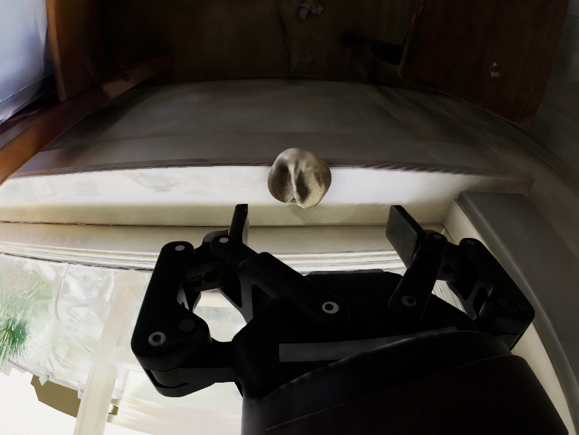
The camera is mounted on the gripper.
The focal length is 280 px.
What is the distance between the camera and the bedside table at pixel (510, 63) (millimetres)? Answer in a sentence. Seen from the camera, the bedside table at pixel (510, 63) lies at a depth of 344 mm.
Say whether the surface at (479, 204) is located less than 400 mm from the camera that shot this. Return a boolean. true
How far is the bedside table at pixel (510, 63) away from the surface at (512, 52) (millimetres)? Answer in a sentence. The vector from the bedside table at pixel (510, 63) to the surface at (512, 52) has a length of 23 mm.
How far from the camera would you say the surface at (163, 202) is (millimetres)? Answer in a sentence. The depth of the surface at (163, 202) is 301 mm.
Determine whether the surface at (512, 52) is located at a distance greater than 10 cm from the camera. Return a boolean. true
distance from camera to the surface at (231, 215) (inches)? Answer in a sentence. The estimated depth of the surface at (231, 215) from the camera is 12.5 in.
